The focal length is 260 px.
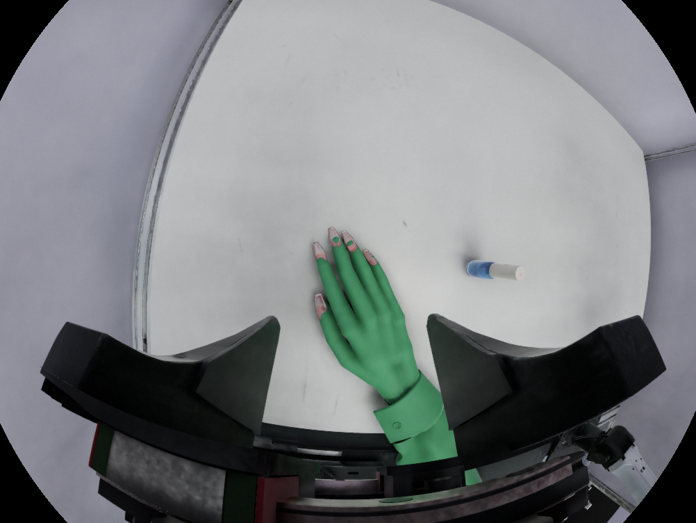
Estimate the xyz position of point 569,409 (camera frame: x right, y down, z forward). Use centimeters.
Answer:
(4.8, 3.2, 3.6)

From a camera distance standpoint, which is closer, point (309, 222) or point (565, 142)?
point (309, 222)

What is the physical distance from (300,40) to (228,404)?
0.41 meters

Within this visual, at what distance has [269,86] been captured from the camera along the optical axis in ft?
0.88

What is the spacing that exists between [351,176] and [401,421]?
0.28 m

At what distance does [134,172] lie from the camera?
0.27 m

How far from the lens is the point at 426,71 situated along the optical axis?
29.2 cm

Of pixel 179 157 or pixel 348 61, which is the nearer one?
pixel 179 157

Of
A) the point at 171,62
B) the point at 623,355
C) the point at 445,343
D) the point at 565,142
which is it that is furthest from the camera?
the point at 565,142

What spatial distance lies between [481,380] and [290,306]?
0.23 metres

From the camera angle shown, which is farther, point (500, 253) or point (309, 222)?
point (500, 253)

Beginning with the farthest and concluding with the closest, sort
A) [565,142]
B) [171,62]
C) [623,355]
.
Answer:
1. [565,142]
2. [171,62]
3. [623,355]

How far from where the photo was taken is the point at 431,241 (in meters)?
0.30

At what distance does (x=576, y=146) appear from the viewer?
0.33 meters

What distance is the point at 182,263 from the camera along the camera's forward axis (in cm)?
26.4

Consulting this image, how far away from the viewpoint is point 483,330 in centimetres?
31.1

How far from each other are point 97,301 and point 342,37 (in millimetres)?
488

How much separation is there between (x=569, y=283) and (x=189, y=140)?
0.61m

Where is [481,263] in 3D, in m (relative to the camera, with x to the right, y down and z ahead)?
(0.150, 0.002, 0.270)

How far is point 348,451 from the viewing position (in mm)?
299

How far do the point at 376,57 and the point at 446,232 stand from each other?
0.848ft

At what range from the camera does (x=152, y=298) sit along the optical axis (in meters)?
0.26

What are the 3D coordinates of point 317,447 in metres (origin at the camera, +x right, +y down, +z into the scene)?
(-0.042, 0.254, 0.295)
